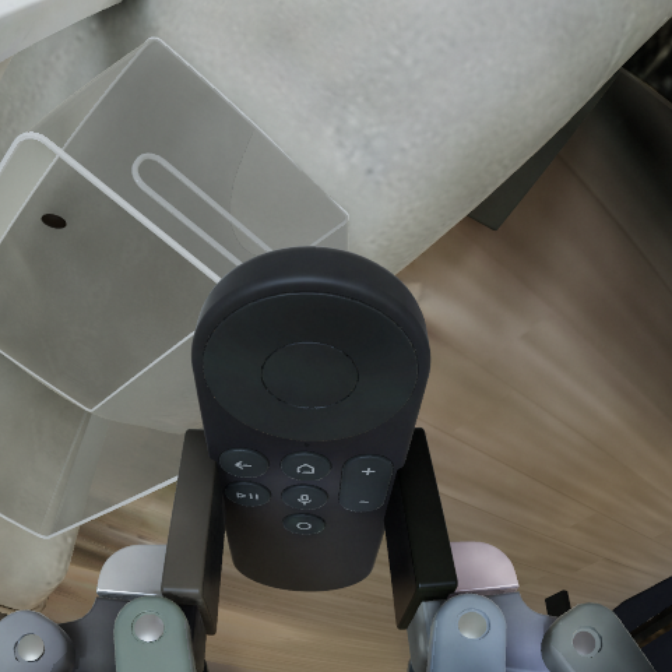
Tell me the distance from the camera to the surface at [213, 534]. 9.4 centimetres
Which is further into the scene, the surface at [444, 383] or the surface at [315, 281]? the surface at [444, 383]
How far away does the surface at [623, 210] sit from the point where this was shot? 81.2 centimetres
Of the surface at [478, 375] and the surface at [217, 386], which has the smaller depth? the surface at [217, 386]
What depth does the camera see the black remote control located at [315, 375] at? 8.4 centimetres
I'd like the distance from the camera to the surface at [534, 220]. 82.6 centimetres
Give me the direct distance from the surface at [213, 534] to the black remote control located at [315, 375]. 3.7 centimetres
